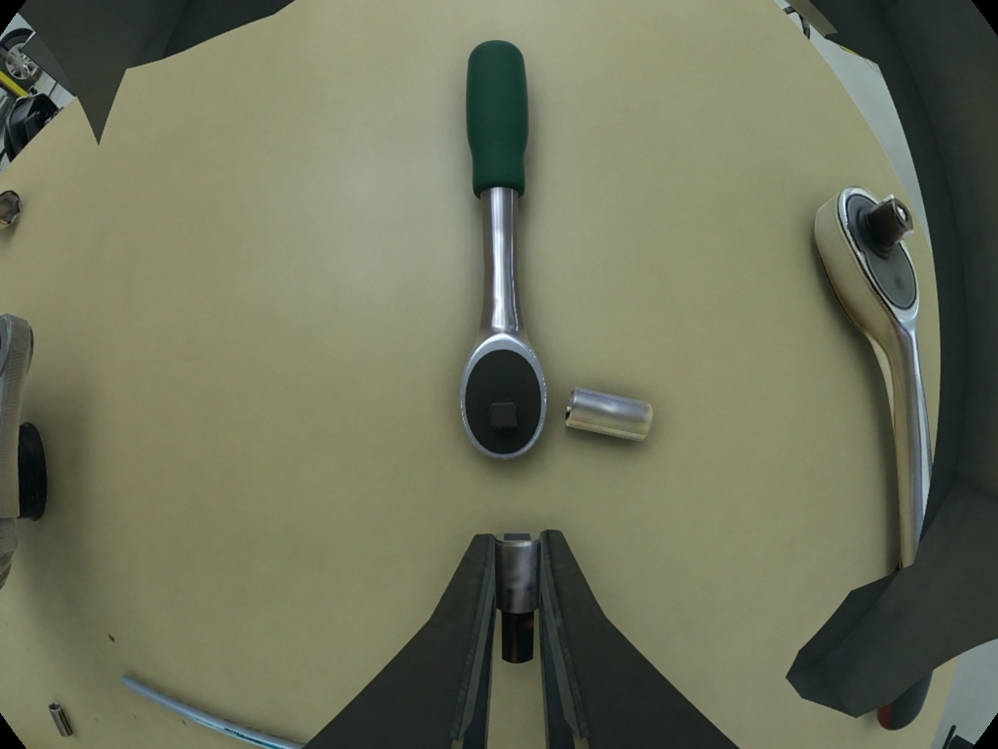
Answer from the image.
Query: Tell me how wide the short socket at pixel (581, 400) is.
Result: 1.1 cm.
